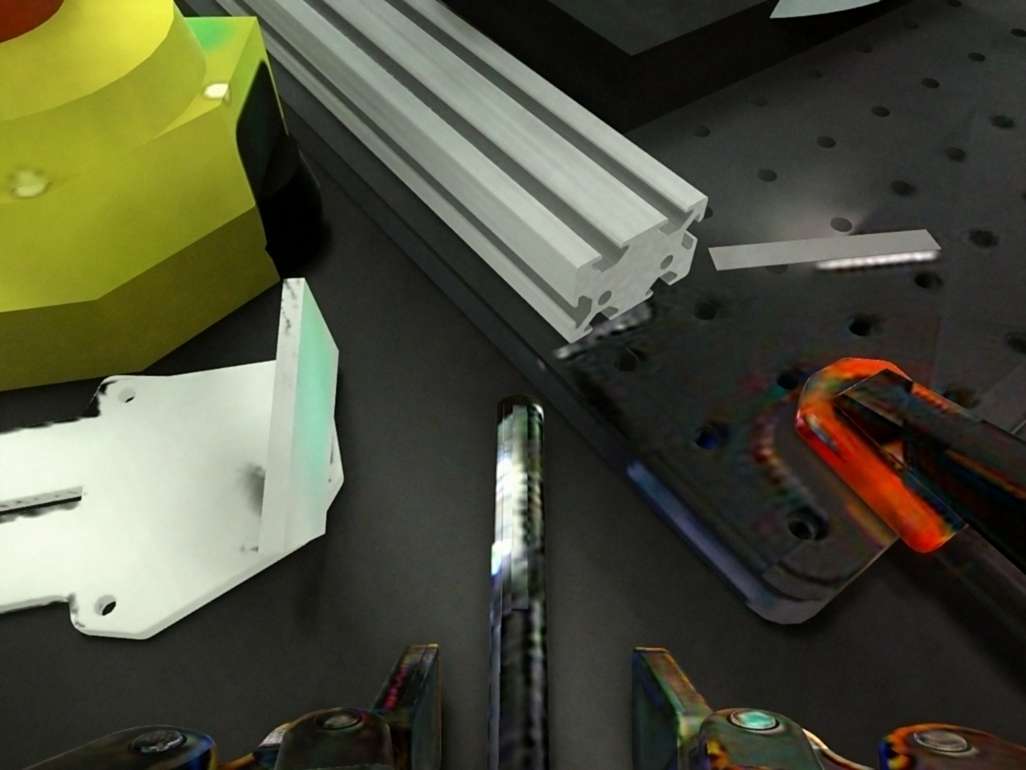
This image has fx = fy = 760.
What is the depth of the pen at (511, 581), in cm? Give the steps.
Real size ≈ 1.1 cm
Edges: (491, 581), (547, 581)
Size in the image = 547 − 491 = 56 px
Depth = focal length × real size ÷ size in the image = 760 × 1.1 ÷ 56 = 14.9 cm
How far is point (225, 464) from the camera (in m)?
0.163
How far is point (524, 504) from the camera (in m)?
0.149
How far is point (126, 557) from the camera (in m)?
0.150
